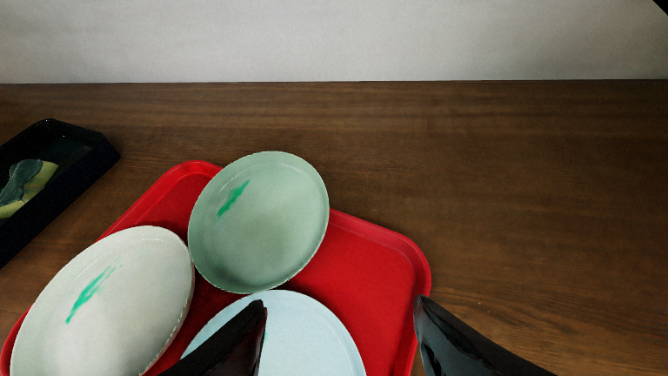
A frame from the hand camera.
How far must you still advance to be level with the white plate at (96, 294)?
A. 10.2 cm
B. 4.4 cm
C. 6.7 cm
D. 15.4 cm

D.

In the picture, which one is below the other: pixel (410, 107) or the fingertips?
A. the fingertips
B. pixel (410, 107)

A.

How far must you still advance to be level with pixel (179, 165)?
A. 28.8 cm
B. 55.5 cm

A.

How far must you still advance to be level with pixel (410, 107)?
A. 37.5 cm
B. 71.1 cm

A.

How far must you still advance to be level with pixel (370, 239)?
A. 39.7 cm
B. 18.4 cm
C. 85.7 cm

B.

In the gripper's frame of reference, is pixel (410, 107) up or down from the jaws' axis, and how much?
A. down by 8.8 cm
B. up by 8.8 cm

B.

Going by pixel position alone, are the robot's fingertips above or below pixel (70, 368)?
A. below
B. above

B.

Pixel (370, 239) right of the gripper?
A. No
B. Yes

B.

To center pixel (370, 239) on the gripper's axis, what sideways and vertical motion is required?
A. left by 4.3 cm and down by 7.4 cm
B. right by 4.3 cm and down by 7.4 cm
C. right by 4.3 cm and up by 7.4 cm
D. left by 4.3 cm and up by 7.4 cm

B.

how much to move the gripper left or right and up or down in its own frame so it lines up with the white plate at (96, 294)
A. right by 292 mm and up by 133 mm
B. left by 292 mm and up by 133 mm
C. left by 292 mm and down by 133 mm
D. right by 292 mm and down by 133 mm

C.

